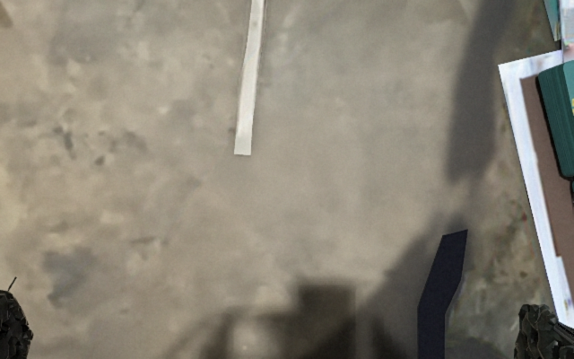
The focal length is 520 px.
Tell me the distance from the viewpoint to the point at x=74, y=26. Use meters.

It's 0.371 meters away.

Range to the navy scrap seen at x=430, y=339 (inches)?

I'd say 15.0 inches.

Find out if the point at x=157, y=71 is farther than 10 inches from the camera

Yep.

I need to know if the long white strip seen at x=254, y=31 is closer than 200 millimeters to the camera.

Nope.

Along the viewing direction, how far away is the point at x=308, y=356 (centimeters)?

Around 38.3 centimeters.

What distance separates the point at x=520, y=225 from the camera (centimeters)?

Its depth is about 38.4 centimeters.

